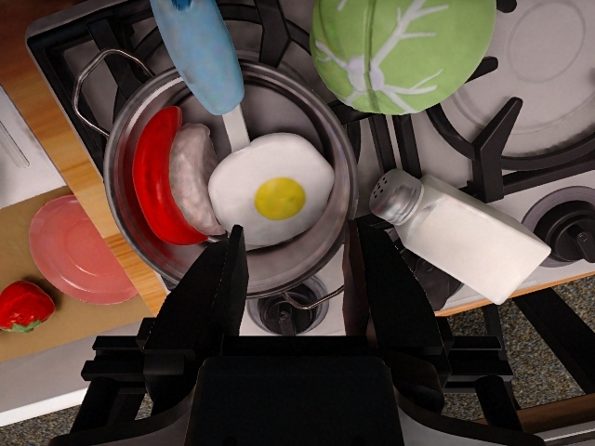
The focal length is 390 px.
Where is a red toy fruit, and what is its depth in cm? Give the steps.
Position in the image: (20, 301)
Opposite edges: (27, 281), (27, 332)
Size in pixels = 332 - 281 = 51 px
Actual size ~ 4.1 cm
Depth = focal length * actual size / size in pixels = 390 * 4.1 / 51 = 31.4 cm
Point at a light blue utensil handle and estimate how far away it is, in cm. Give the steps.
Position in the image: (207, 38)
Opposite edges: (183, 80), (237, 57)
Size in pixels = sqrt((237 - 183)**2 + (80 - 57)**2) = 59 px
Actual size ~ 1.8 cm
Depth = focal length * actual size / size in pixels = 390 * 1.8 / 59 = 11.9 cm
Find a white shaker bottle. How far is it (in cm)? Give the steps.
Position in the image: (489, 265)
Opposite edges: (415, 204), (528, 275)
Size in pixels = sqrt((528 - 415)**2 + (275 - 204)**2) = 133 px
Actual size ~ 6.0 cm
Depth = focal length * actual size / size in pixels = 390 * 6.0 / 133 = 17.6 cm
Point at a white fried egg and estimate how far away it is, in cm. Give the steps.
Position in the image: (254, 184)
Opposite edges: (219, 221), (324, 158)
Size in pixels = sqrt((324 - 219)**2 + (221 - 158)**2) = 122 px
Actual size ~ 5.2 cm
Depth = focal length * actual size / size in pixels = 390 * 5.2 / 122 = 16.6 cm
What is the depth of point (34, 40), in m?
0.160
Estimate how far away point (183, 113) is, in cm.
16.4
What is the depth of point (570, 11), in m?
0.162
